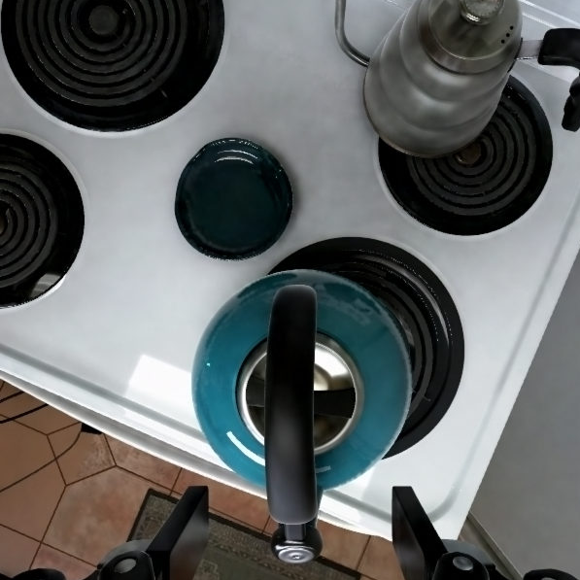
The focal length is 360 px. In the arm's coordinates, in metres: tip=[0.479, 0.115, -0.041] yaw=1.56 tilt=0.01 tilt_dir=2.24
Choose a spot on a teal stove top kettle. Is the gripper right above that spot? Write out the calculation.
Teal stove top kettle: at (285, 325)
Going straight down, the gripper lands at: (302, 447)
Error right in the picture ≈ -0.011 m
Error up in the picture ≈ 0.064 m
Picture right, in the arm's axes = (cos(yaw), sin(yaw)) = (cos(1.56), sin(1.56)) = (0.011, 1.000)
Picture up, in the arm's axes = (-sin(yaw), cos(yaw)) = (-1.000, 0.011)
Move = error right × picture right + error up × picture up = -0.011 × (0.011, 1.000) + 0.064 × (-1.000, 0.011) = (-0.064, -0.010) m
New position = tip + move = (0.479, 0.115) + (-0.064, -0.010) = (0.415, 0.105) m
Length of the move = √((-0.064)² + (-0.010)²) = 0.065 m
Lined up (within 0.02 m)? 0.065 ≥ 0.02, so no
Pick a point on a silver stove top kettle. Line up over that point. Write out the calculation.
Silver stove top kettle: at (424, 97)
Going straight down, the gripper lands at: (302, 447)
Error right in the picture ≈ 0.105 m
Error up in the picture ≈ 0.257 m
Picture right, in the arm's axes = (cos(yaw), sin(yaw)) = (cos(1.56), sin(1.56)) = (0.011, 1.000)
Picture up, in the arm's axes = (-sin(yaw), cos(yaw)) = (-1.000, 0.011)
Move = error right × picture right + error up × picture up = 0.105 × (0.011, 1.000) + 0.257 × (-1.000, 0.011) = (-0.256, 0.108) m
New position = tip + move = (0.479, 0.115) + (-0.256, 0.108) = (0.223, 0.223) m
Length of the move = √((-0.256)² + 0.108²) = 0.278 m
Lined up before moving (within 0.02 m)? 0.278 ≥ 0.02, so no
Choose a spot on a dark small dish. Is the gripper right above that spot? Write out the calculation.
Dark small dish: at (215, 221)
Going straight down, the gripper lands at: (302, 447)
Error right in the picture ≈ -0.098 m
Error up in the picture ≈ 0.165 m
Picture right, in the arm's axes = (cos(yaw), sin(yaw)) = (cos(1.56), sin(1.56)) = (0.011, 1.000)
Picture up, in the arm's axes = (-sin(yaw), cos(yaw)) = (-1.000, 0.011)
Move = error right × picture right + error up × picture up = -0.098 × (0.011, 1.000) + 0.165 × (-1.000, 0.011) = (-0.166, -0.096) m
New position = tip + move = (0.479, 0.115) + (-0.166, -0.096) = (0.313, 0.019) m
Length of the move = √((-0.166)² + (-0.096)²) = 0.192 m
Lined up (within 0.02 m)? 0.192 ≥ 0.02, so no
